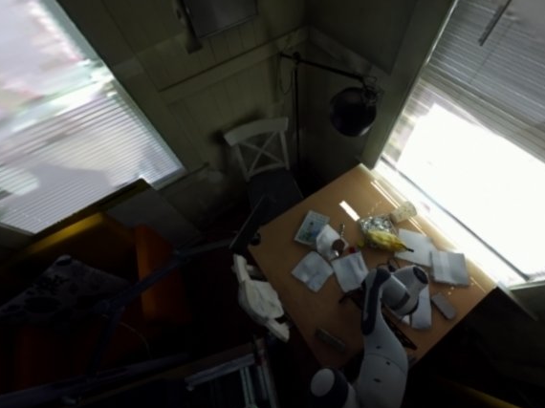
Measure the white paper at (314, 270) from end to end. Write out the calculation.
Real span ~ 15.6 cm
Opposite edges: (301, 260), (325, 280)
Span in the image = sqrt((325 - 301)**2 + (280 - 260)**2) = 31 px
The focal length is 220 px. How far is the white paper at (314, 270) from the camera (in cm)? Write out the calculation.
Distance from the camera = focal length * real span / span in the image = 220 * 15.6 / 31 = 110.7 cm
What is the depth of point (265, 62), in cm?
128.0
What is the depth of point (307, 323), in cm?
104.2
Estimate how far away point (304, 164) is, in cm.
234.4
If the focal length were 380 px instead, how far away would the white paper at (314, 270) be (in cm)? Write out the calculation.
Distance from the camera = focal length * real span / span in the image = 380 * 15.6 / 31 = 191.2 cm
